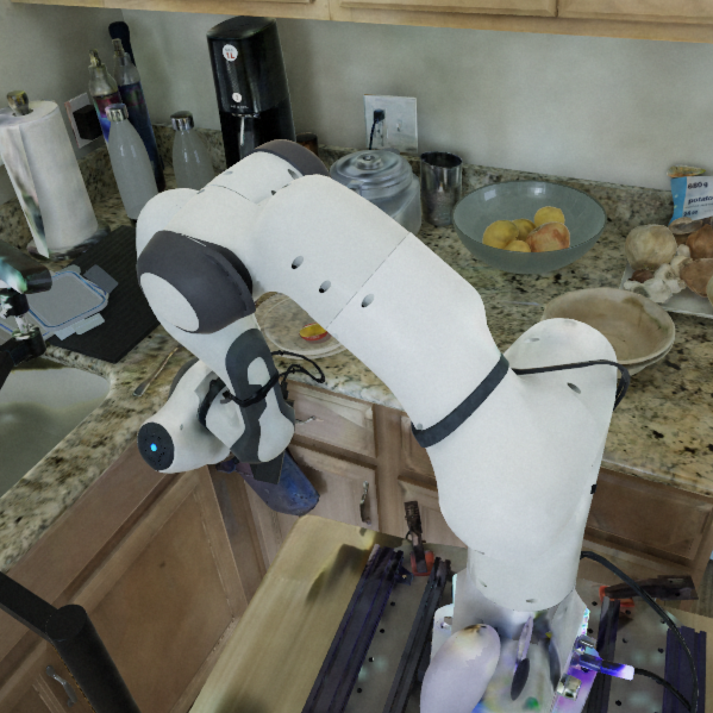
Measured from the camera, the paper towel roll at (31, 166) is 1.50 m away.
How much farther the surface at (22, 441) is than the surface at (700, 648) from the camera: 0.68 m.
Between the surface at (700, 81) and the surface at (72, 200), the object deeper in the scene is the surface at (72, 200).
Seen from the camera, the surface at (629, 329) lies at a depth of 1.26 m.
